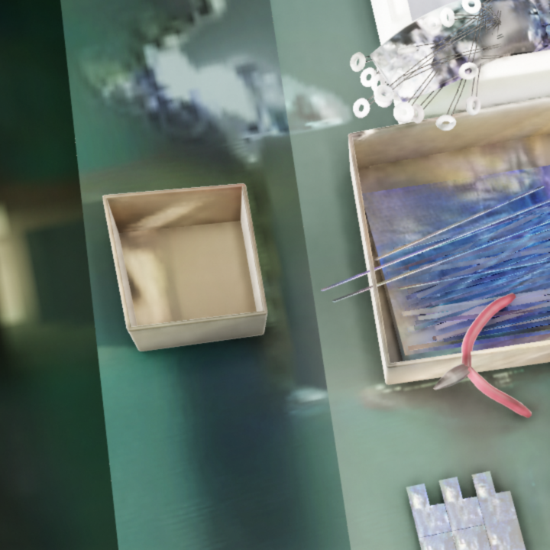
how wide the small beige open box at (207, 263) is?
approximately 0.12 metres
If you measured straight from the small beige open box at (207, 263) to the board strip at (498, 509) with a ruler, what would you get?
approximately 0.33 metres
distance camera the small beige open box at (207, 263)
approximately 2.04 metres
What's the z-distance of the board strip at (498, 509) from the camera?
approximately 1.93 metres
